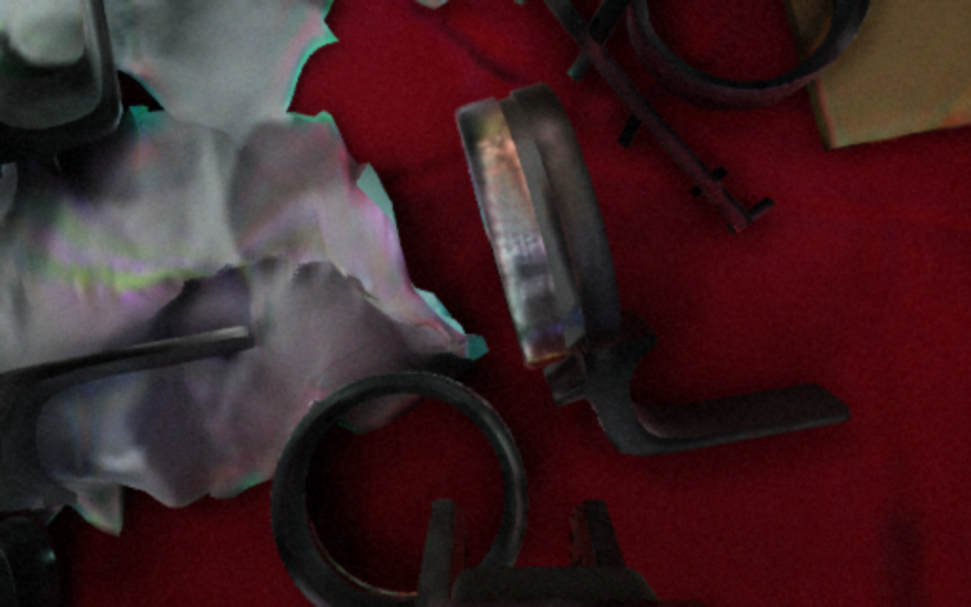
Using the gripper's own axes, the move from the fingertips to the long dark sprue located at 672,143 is 4.9 cm right, 8.4 cm up and 7.5 cm forward.
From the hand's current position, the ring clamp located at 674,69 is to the right.
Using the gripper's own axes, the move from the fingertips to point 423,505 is 2.7 cm left, 2.2 cm down and 4.0 cm forward.
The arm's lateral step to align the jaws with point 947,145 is 14.3 cm right.
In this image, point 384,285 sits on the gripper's left.
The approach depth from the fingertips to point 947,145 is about 8.7 cm.
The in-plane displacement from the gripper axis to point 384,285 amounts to 3.6 cm left and 4.9 cm up.
